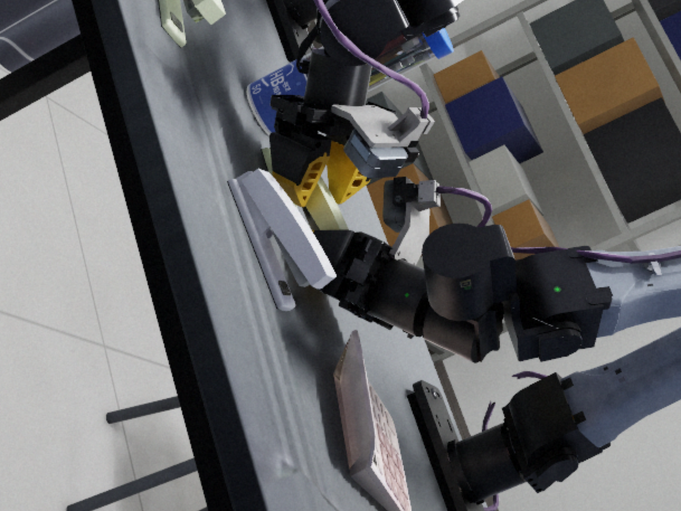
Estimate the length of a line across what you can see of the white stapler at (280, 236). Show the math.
Physical size ≈ 11.0 cm
Endpoints: (250, 171), (304, 287)
Size in pixels = √((304 − 250)² + (287 − 171)²) = 128 px
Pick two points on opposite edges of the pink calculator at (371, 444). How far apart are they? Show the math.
Physical size ≈ 14.4 cm
Endpoints: (350, 337), (384, 507)
Size in pixels = √((384 − 350)² + (507 − 337)²) = 173 px
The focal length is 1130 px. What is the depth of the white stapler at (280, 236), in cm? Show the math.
Distance = focal length × physical size ÷ size in pixels = 1130 × 11.0 ÷ 128 = 97.1 cm
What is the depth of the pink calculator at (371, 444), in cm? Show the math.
Distance = focal length × physical size ÷ size in pixels = 1130 × 14.4 ÷ 173 = 94.1 cm
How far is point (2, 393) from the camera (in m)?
1.844
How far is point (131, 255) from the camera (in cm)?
251.6
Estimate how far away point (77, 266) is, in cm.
226.7
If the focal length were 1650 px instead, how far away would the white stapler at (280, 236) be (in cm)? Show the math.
Distance = focal length × physical size ÷ size in pixels = 1650 × 11.0 ÷ 128 = 141.8 cm
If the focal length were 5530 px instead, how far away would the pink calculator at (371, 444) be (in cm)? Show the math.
Distance = focal length × physical size ÷ size in pixels = 5530 × 14.4 ÷ 173 = 460.3 cm
